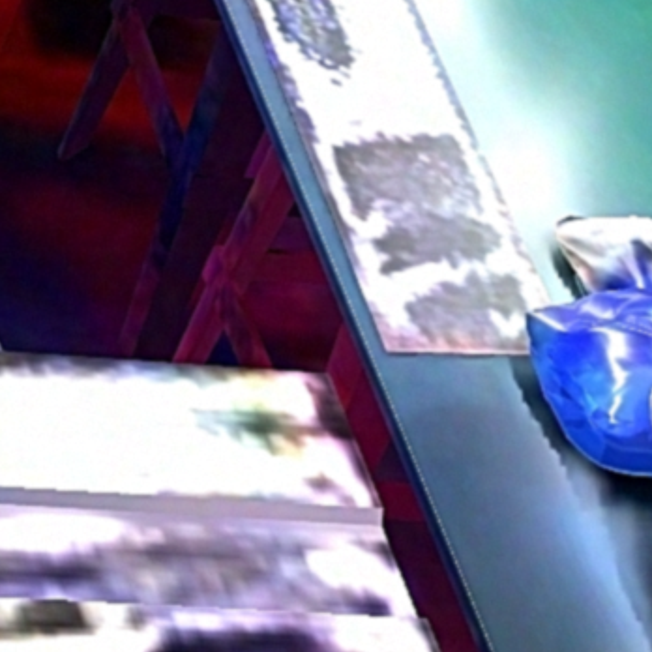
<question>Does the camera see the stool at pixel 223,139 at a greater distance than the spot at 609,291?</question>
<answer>yes</answer>
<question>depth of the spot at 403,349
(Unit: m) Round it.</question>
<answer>2.3 metres</answer>
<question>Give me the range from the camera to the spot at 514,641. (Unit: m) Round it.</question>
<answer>2.1 metres</answer>
